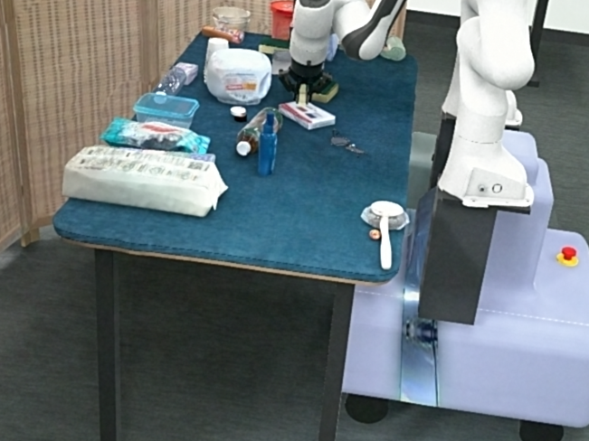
(1) From the camera, how far is the large white plastic container seen at (235, 77)?
[1] 1.74 m
[2] 3.69 m
[3] 1.19 m
[4] 2.53 m
Solution: 4
(2) Next, the distance between the cream large tissue pack seen at (166, 191) and the spot at pixel (219, 297).
[1] 1.17 m
[2] 0.60 m
Solution: 1
(3) Estimate the true distance between the large white plastic container seen at (235, 77) and the spot at pixel (12, 281).
[1] 2.03 m
[2] 1.11 m
Solution: 2
(4) Which lies at the greater depth: the spot at pixel (12, 281) or the cream large tissue pack seen at (166, 191)?
[1] the spot at pixel (12, 281)
[2] the cream large tissue pack seen at (166, 191)
Solution: 1
(5) Using depth, how far is the spot at pixel (215, 77) from the spot at pixel (269, 380)?
[1] 1.92 m
[2] 0.88 m
Solution: 2
(6) Measure the straight-line distance from the spot at pixel (107, 326) to the spot at pixel (203, 369).
[1] 0.68 m
[2] 2.12 m
[3] 1.20 m
Solution: 1
(7) Say which is nearer to the lens: the spot at pixel (107, 326) or the spot at pixel (269, 380).
[1] the spot at pixel (107, 326)
[2] the spot at pixel (269, 380)
Solution: 1
